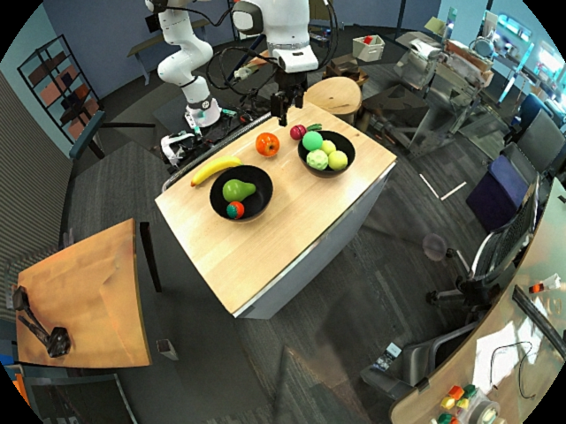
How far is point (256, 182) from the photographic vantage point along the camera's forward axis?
628 millimetres

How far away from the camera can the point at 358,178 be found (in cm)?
63.8

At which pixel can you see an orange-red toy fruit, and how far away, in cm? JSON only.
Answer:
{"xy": [271, 142], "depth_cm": 63.7}

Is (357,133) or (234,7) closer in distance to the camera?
(234,7)

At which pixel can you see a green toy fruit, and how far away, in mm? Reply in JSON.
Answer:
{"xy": [235, 185], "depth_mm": 566}

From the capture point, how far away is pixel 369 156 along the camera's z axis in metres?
0.679

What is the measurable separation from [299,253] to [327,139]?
0.377 metres

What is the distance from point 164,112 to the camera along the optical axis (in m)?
1.098

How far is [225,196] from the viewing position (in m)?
0.576

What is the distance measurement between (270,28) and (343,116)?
73.0cm

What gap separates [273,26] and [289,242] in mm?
491

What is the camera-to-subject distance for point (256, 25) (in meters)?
0.316

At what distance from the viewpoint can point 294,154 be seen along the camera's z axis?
2.285 ft

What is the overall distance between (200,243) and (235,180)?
196 millimetres

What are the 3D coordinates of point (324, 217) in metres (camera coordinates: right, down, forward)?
(0.110, 0.015, 0.583)

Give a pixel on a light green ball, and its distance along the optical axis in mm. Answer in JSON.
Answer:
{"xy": [309, 140], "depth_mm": 605}

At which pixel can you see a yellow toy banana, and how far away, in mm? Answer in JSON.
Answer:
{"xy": [217, 167], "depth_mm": 654}

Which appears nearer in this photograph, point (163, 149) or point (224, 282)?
point (224, 282)

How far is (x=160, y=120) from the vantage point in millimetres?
1062

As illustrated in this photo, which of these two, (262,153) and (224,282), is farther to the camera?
(262,153)

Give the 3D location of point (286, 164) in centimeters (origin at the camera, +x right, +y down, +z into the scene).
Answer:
(1.2, -14.8, 67.7)
